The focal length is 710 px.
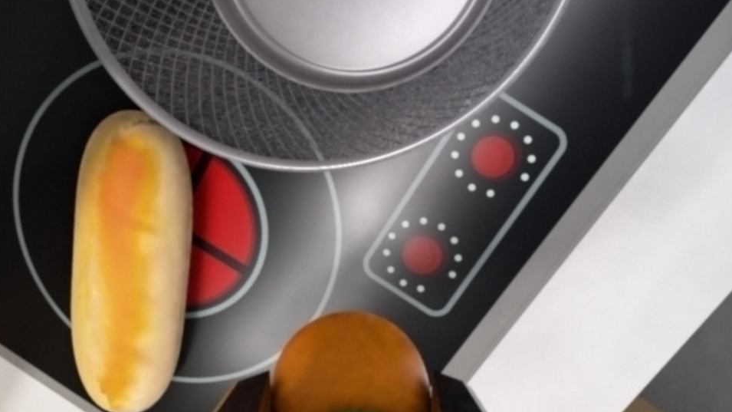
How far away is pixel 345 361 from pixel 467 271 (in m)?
0.081

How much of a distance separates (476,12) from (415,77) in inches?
1.02

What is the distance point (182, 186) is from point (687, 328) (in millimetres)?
165

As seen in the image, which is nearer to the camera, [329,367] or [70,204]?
[329,367]

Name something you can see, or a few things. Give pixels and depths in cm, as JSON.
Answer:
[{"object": "grey mesh container", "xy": [376, 19], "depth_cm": 21.4}]

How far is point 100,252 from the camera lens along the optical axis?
21.6cm

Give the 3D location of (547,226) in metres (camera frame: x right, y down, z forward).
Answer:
(0.057, 0.006, 0.224)

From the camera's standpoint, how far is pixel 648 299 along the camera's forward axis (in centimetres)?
22.8

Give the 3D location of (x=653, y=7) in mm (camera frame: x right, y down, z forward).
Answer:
(82, -56, 203)

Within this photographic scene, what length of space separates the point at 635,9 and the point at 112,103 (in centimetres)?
16.7

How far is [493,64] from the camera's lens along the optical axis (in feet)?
0.574

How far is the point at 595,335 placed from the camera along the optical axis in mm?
234

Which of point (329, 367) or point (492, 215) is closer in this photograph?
point (329, 367)

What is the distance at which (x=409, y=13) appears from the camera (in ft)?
0.696

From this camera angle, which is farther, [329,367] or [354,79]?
[354,79]

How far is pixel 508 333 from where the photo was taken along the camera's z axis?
0.239 m

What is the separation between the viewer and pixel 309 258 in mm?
241

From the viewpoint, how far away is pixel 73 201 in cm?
25.0
